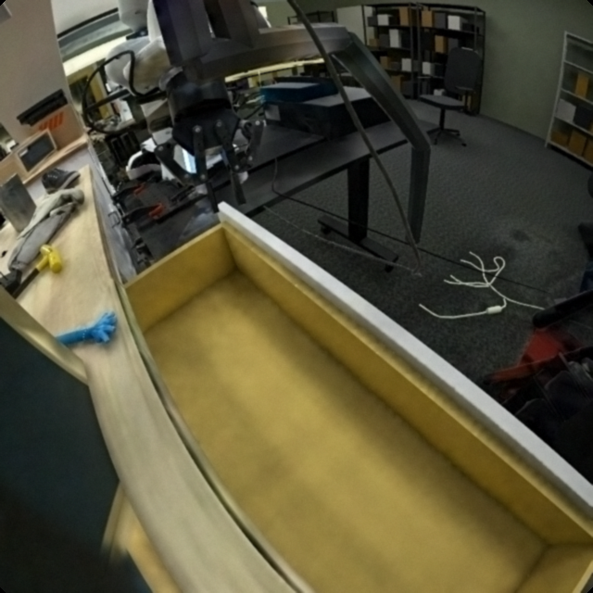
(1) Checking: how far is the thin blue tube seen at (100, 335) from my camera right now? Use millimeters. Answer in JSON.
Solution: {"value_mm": 231}
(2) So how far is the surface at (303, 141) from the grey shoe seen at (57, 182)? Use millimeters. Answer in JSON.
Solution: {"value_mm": 798}
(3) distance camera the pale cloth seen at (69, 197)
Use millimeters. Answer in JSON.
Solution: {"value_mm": 475}
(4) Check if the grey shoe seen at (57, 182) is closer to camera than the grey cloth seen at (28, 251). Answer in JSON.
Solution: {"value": false}
